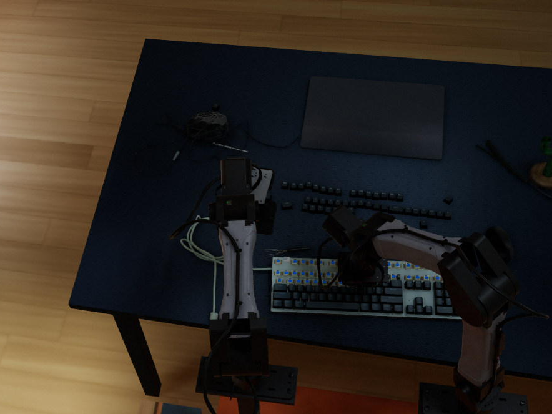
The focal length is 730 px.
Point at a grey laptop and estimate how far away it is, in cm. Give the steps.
Position in the image: (333, 128)
Edges: (305, 110), (443, 123)
Size in the image = √((443 − 305)² + (123 − 110)²) = 139 px
True size ≈ 35.4 cm
Distance from the camera = focal length × true size / size in the image = 730 × 35.4 / 139 = 185.9 cm
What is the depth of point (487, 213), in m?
1.727
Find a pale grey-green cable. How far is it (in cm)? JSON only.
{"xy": [213, 314], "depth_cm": 162.0}
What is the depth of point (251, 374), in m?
1.189
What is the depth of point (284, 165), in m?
1.866
